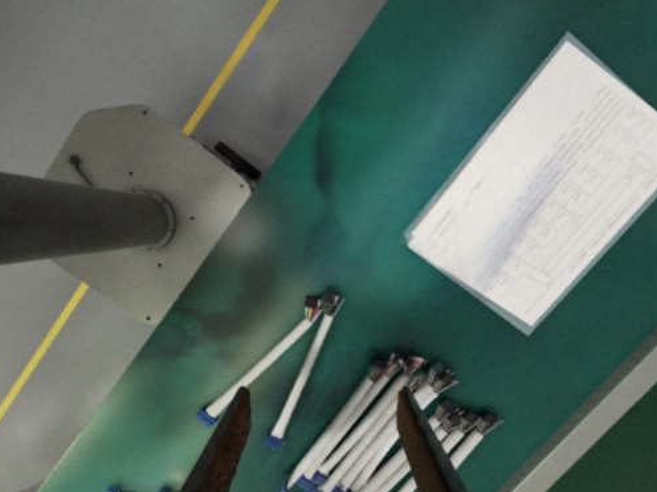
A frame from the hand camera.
Q: In terms of distance from the camera, by what margin does the cable harness at (319, 479) exceed the point at (188, 486), in centimetres? Answer in a sentence.
A: The gap is 21.5 centimetres.
Q: How far from the camera would you say the white cable at (303, 326) is, in centimetres? Tell me briefly.
A: Roughly 26.3 centimetres from the viewpoint.
Q: What depth would a depth sensor at the camera report for the point at (608, 136), in centimetres? Tell me briefly.
A: Around 25.6 centimetres.
Q: Find out if the white paper sheets at (563, 217) is farther than 20 centimetres from the camera
A: yes
Q: Which one is less deep in the scene, the point at (126, 314) or the point at (477, 409)? Tell me briefly.
A: The point at (477, 409), it seems.
Q: Estimate depth: the point at (509, 233). (in centimetres) Tell me briefly.
A: Roughly 26.6 centimetres.
Q: What's the depth of the point at (566, 466) in this frame, in centimetres? Answer in a sentence.
A: That's 29.9 centimetres.
Q: Depth estimate for the point at (492, 376), please. (in centimetres) Tell me briefly.
A: Around 29.3 centimetres.
